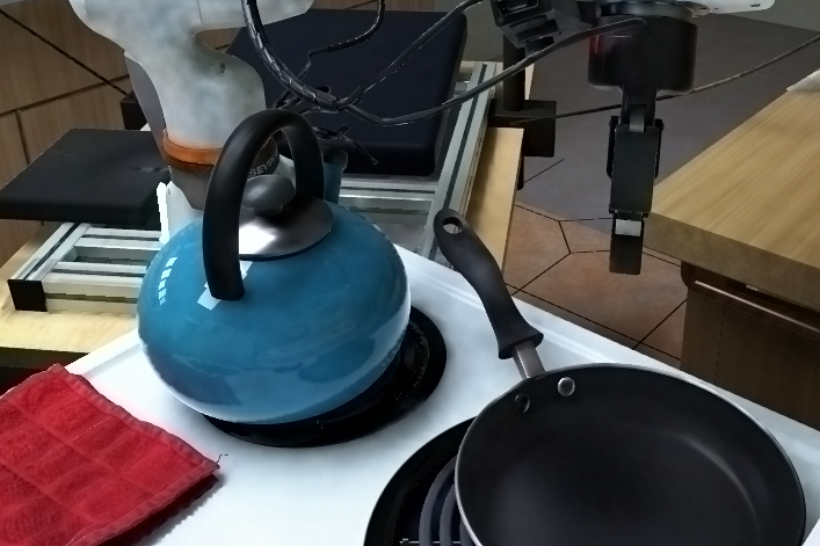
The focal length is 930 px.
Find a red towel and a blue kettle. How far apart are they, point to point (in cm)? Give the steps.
Red towel: pixel (19, 501), depth ≈ 58.6 cm
Blue kettle: pixel (212, 351), depth ≈ 60.4 cm
Gap in the image plane ≈ 14.7 cm
Depth gap = 60.4 - 58.6 = 1.8 cm
Straight-line distance = √(gap in the image plane² + depth gap²) = √(14.7² + 1.8²) = 14.8 cm
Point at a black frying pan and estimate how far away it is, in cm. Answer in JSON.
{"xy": [694, 499], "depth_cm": 57.8}
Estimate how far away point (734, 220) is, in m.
0.92
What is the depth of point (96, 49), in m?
1.78
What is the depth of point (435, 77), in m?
1.49
